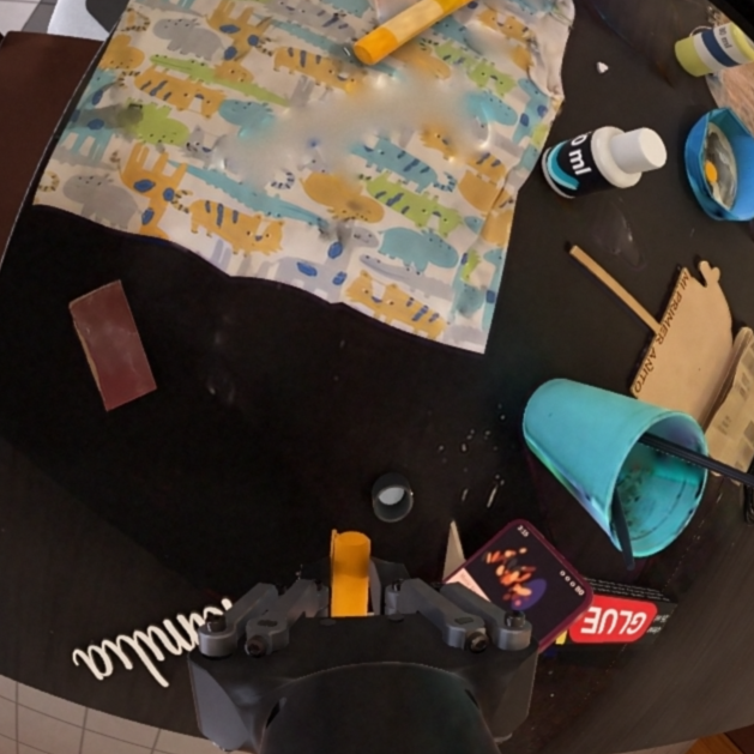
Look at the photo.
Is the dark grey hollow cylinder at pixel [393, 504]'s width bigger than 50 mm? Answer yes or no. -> No
